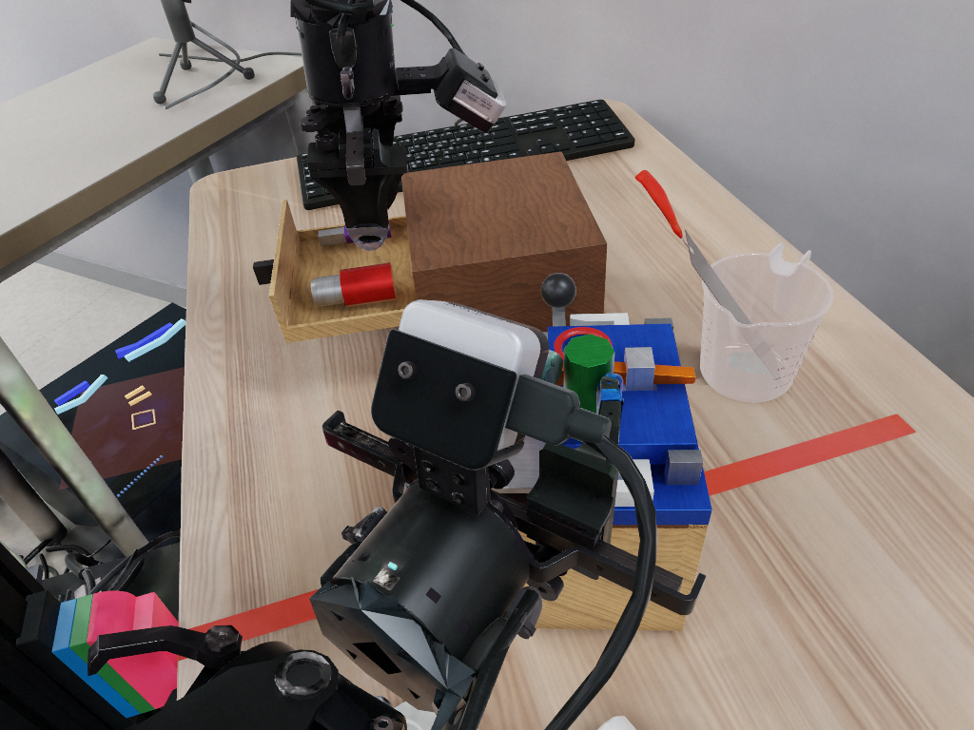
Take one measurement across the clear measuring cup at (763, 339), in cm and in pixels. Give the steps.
Physical size: about 11.7 cm
Edge pixels: (759, 401), (770, 252)
Apparent size = sqrt((770 - 759)^2 + (401 - 252)^2) = 149 px
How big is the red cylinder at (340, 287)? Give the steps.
Physical size: about 6.5 cm
Edge pixels: (311, 292), (394, 280)
Apparent size = sqrt((394 - 311)^2 + (292 - 280)^2) = 84 px
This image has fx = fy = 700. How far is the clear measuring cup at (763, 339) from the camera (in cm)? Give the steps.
Depth = focal length * physical size / apparent size = 700 * 11.7 / 149 = 55.0 cm
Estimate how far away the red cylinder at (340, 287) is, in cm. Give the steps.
Depth = focal length * physical size / apparent size = 700 * 6.5 / 84 = 54.2 cm
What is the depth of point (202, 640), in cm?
21.0
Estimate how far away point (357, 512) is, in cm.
50.6
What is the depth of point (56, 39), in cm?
148.7
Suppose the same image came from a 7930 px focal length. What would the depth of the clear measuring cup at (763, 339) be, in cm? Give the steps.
Depth = focal length * physical size / apparent size = 7930 * 11.7 / 149 = 622.7 cm
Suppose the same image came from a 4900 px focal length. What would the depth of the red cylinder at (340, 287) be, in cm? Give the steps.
Depth = focal length * physical size / apparent size = 4900 * 6.5 / 84 = 379.2 cm
